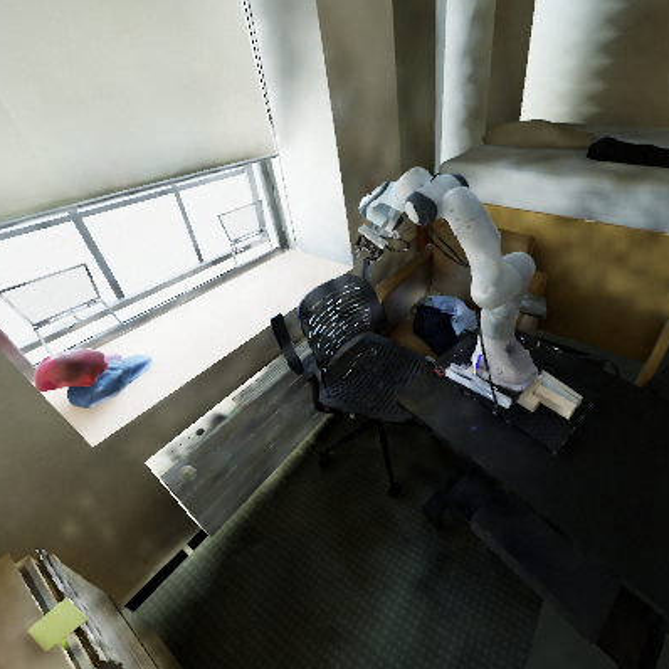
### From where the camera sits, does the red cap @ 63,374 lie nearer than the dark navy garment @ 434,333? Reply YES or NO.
YES

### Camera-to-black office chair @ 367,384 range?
5 feet

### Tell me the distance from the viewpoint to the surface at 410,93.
8 feet

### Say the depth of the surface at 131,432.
4 feet

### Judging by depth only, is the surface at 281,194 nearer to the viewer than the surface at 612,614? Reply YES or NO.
NO

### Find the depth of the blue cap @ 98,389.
5 feet

